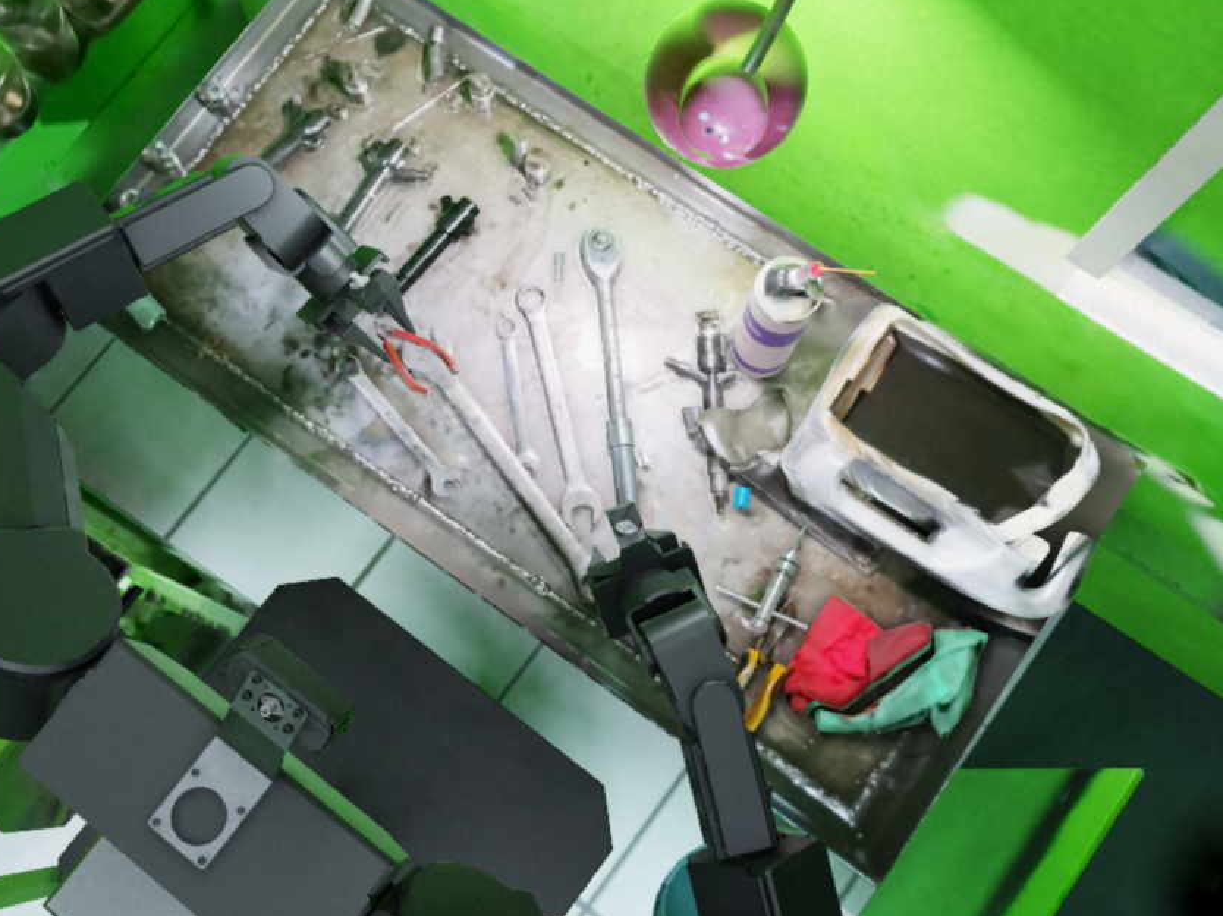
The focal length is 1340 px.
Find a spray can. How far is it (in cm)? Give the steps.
Location: (758, 348)
Edges: (758, 273), (808, 322)
Apparent span = sqrt((808 - 758)^2 + (322 - 273)^2) = 70 px
True span: about 6.9 cm
Depth = focal length * true span / apparent span = 1340 * 6.9 / 70 = 132.1 cm
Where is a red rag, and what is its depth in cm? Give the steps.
Location: (829, 667)
Edges: (821, 612), (874, 687)
Apparent span = sqrt((874 - 821)^2 + (687 - 612)^2) = 92 px
True span: about 9.3 cm
Depth = focal length * true span / apparent span = 1340 * 9.3 / 92 = 135.5 cm
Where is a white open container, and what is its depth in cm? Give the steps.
Location: (912, 399)
Edges: (822, 385), (1093, 552)
Apparent span = sqrt((1093 - 822)^2 + (552 - 385)^2) = 318 px
True span: about 32.5 cm
Depth = focal length * true span / apparent span = 1340 * 32.5 / 318 = 136.9 cm
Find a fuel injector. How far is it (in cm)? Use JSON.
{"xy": [299, 126], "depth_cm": 154.3}
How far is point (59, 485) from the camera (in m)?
1.087
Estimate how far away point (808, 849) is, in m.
1.140
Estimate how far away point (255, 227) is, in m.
1.294
